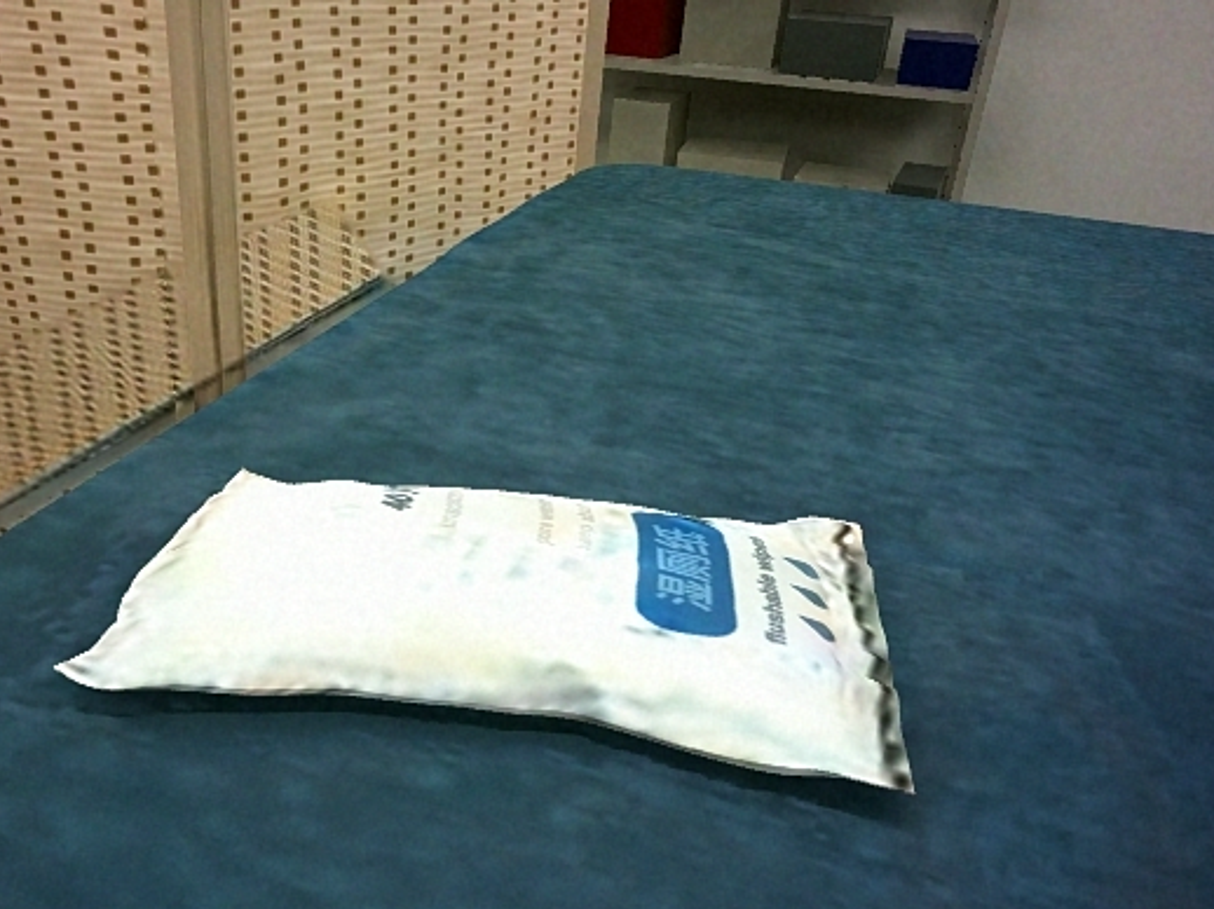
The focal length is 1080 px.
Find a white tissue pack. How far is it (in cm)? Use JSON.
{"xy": [413, 575], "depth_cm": 27.3}
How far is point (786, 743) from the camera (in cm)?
23.9
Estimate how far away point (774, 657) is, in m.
0.253
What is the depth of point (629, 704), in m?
0.247
